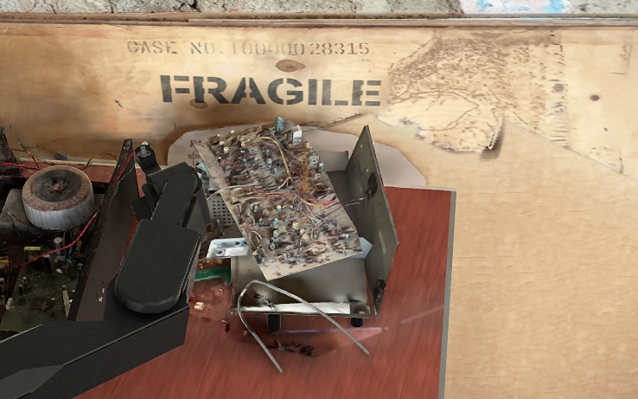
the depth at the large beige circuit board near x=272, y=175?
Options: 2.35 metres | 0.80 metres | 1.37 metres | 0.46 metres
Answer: 2.35 metres
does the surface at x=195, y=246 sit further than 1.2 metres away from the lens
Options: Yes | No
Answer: Yes
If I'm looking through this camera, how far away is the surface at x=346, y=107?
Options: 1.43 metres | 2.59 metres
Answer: 2.59 metres
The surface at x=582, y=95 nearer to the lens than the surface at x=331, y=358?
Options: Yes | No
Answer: No
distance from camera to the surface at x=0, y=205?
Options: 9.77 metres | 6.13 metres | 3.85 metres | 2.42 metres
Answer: 2.42 metres
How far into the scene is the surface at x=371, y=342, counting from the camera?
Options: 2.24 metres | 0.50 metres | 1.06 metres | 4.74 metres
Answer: 2.24 metres
